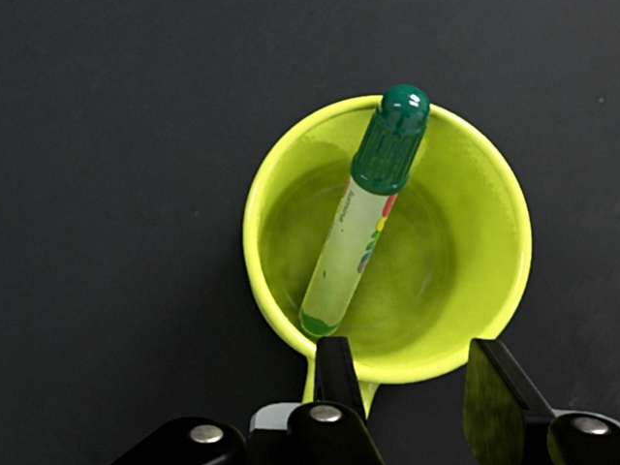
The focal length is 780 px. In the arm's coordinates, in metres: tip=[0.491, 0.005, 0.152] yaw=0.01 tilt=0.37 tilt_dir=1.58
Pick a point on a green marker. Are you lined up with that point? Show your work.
Green marker: at (358, 244)
Going straight down, the gripper lands at: (362, 364)
Offset right in the picture ≈ 0.000 m
Offset up in the picture ≈ 0.038 m
Picture right, in the arm's axes = (cos(yaw), sin(yaw)) = (cos(0.01), sin(0.01)) = (1.000, 0.010)
Picture up, in the arm's axes = (-sin(yaw), cos(yaw)) = (-0.010, 1.000)
Move = offset right · picture right + offset up · picture up = 0.000 · (1.000, 0.010) + 0.038 · (-0.010, 1.000) = (0.000, 0.038) m
Goal = tip + move = (0.491, 0.005) + (0.000, 0.038) = (0.491, 0.043) m
Distance to move = √(0.000² + 0.038²) = 0.038 m
Lined up (within 0.02 m)? 0.038 ≥ 0.02, so no
